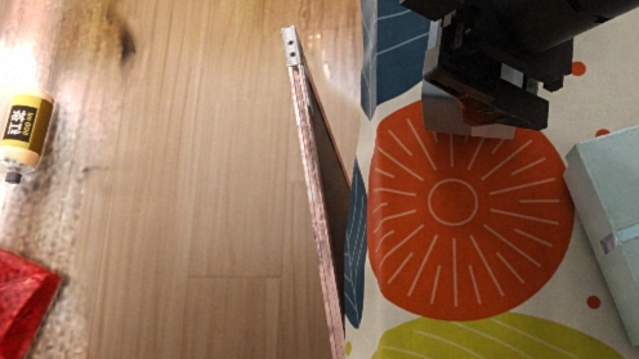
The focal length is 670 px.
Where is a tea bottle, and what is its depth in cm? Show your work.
Pixel: (36, 107)
Endpoints: (11, 183), (36, 87)
Size in pixels = √((36 - 11)² + (183 - 87)²) = 99 px
Real size ≈ 21.7 cm
Depth = focal length × real size / size in pixels = 670 × 21.7 / 99 = 146.9 cm
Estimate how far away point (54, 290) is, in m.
1.375
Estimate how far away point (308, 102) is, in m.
0.697
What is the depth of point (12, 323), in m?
1.339
